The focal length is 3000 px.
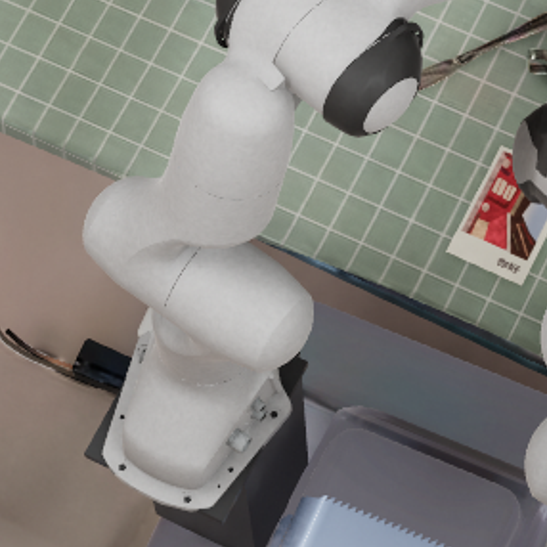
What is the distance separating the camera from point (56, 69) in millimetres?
3461

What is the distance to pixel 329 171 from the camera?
3406 mm

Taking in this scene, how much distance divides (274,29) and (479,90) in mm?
714

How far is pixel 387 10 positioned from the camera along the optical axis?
2756mm

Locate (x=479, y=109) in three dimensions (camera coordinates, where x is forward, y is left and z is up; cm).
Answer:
(342.6, -23.5, 18.7)

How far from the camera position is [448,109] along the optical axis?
342.7 centimetres

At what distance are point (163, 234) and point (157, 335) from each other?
0.23 meters

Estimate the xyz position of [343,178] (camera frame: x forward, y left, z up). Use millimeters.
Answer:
(3402, -79, 107)

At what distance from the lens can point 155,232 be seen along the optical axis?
2.91 metres

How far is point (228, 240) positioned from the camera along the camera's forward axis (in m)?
2.87

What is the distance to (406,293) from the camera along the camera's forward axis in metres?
3.35

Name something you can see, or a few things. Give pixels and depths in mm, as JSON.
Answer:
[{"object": "table knife", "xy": [538, 23], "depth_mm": 3456}]

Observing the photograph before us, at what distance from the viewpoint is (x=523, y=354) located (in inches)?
130.91

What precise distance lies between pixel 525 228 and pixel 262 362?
52.6 centimetres

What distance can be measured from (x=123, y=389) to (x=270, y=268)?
1.326ft
